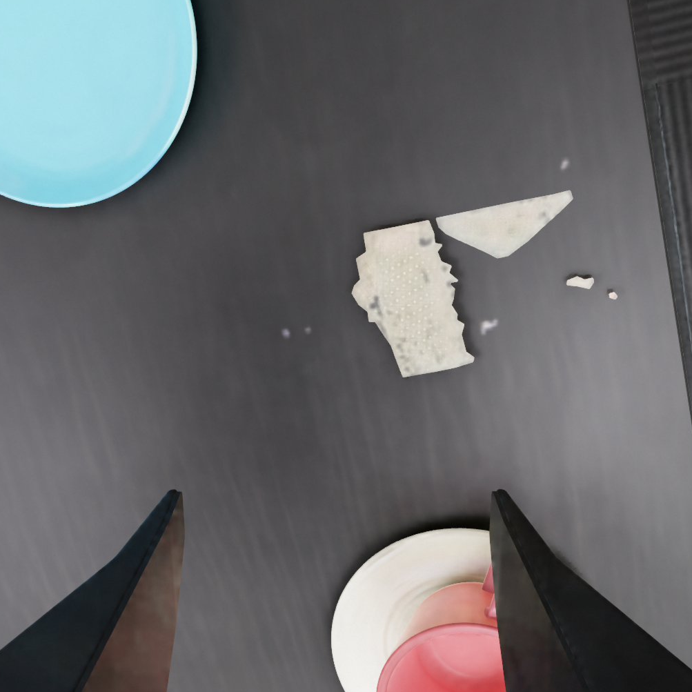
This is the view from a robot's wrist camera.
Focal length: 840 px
The cream jagged flat scrap seen at (408, 283) sits 27 cm from the camera.
Point (139, 425) is at a depth of 30 cm.
Point (691, 351) and point (293, 575) are 81 cm apart.
The vector from the cream jagged flat scrap seen at (408, 283) to point (230, 441) has a length of 9 cm.
The straight-line distance between point (288, 227) and point (139, 425) is 9 cm.
